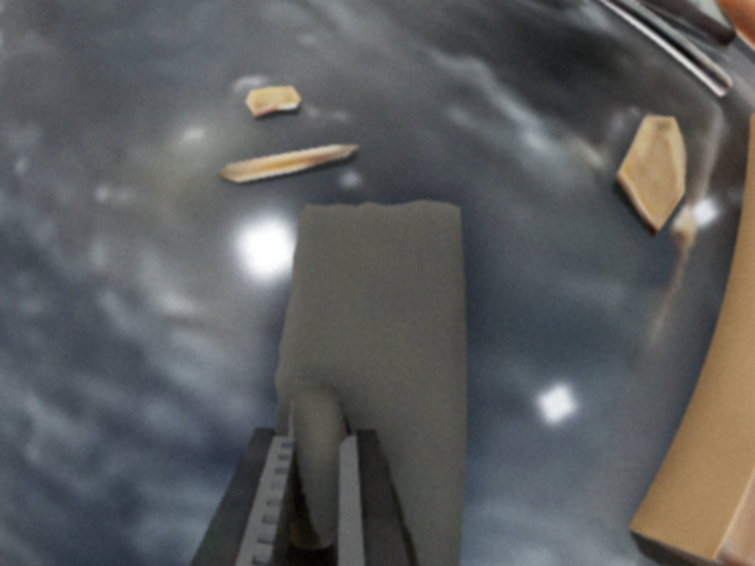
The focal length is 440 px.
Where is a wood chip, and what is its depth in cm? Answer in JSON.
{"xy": [287, 100], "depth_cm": 11.6}
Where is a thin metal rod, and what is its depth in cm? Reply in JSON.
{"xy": [654, 30], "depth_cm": 13.1}
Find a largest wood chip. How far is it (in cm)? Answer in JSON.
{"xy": [655, 170], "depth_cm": 10.8}
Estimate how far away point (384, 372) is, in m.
0.083
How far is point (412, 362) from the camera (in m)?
0.083
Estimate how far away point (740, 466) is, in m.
0.058
